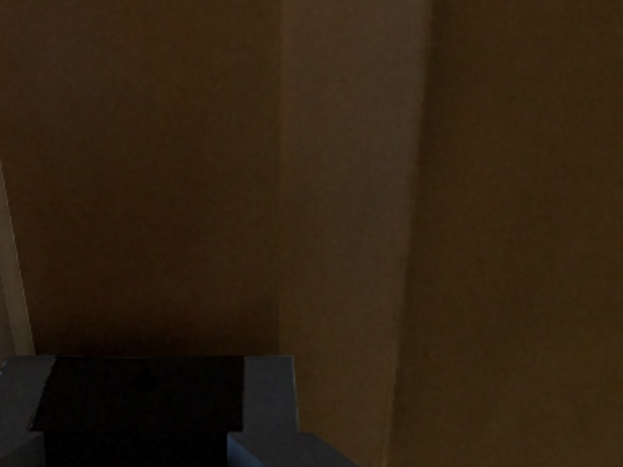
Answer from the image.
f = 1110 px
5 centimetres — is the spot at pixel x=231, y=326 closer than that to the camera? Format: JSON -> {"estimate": false}
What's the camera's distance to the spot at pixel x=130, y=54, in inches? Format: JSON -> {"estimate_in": 3.8}
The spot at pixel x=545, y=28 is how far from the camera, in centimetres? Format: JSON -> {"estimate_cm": 12.6}
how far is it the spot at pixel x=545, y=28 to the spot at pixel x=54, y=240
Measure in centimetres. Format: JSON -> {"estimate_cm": 6.0}
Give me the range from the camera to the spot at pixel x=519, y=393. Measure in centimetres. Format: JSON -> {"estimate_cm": 16.9}
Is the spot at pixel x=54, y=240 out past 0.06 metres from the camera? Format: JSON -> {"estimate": true}
